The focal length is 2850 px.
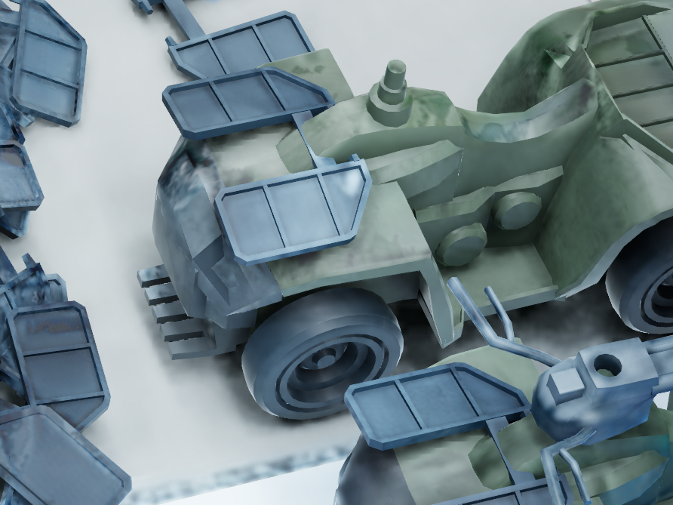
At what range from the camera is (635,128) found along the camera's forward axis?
0.79m

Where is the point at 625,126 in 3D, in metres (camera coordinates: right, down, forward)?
(0.080, -0.035, 0.791)

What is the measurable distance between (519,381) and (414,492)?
4.5 centimetres

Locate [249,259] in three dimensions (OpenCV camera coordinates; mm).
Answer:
(-23, 2, 745)

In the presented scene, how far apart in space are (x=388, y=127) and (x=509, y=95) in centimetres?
7.5

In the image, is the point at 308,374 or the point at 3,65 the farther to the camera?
the point at 3,65

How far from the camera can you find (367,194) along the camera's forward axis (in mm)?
761

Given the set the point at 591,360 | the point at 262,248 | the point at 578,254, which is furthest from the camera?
the point at 578,254

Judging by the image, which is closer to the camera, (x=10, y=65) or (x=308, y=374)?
(x=308, y=374)

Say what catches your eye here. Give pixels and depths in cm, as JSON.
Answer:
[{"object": "blue-grey panel", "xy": [299, 218], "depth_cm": 75.5}]

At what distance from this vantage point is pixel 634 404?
27.46 inches

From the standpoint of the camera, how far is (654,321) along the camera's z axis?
2.722 feet

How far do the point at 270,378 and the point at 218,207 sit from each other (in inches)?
2.16

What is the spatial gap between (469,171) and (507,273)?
1.57 inches

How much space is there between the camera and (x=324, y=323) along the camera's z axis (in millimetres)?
770

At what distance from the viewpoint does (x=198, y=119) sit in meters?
0.77

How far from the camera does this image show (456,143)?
778 millimetres

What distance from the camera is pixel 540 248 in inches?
32.36
